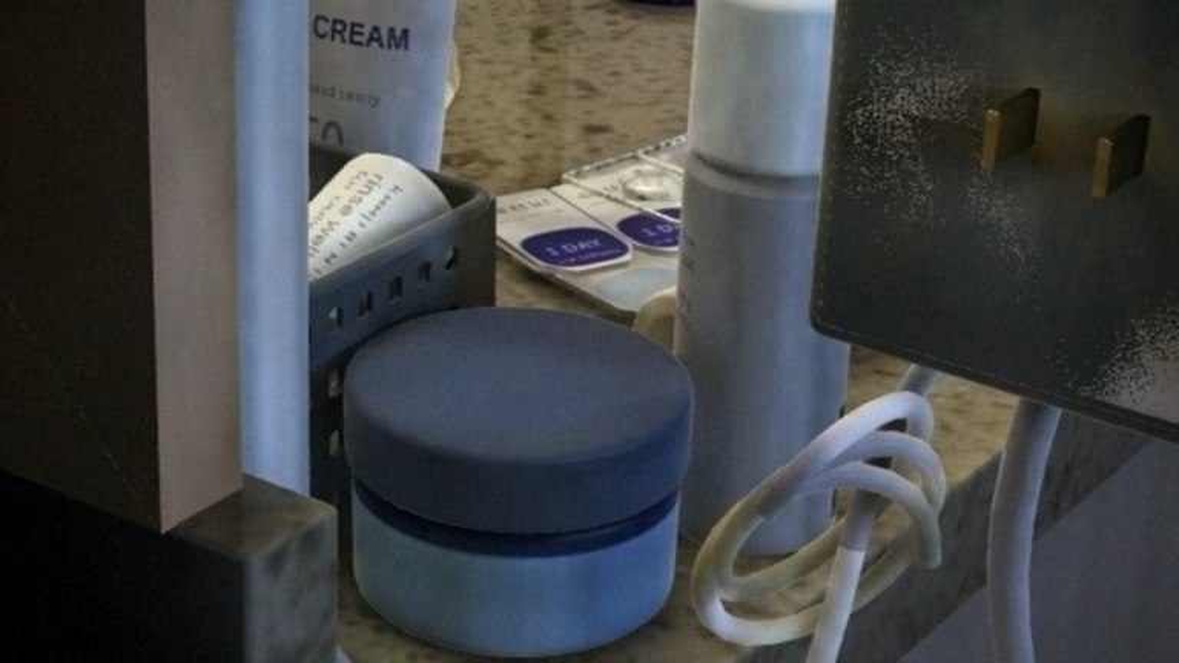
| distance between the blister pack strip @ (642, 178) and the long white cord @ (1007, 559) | 0.41 meters |
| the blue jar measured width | 0.06 meters |
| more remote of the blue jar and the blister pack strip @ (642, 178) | The blister pack strip |
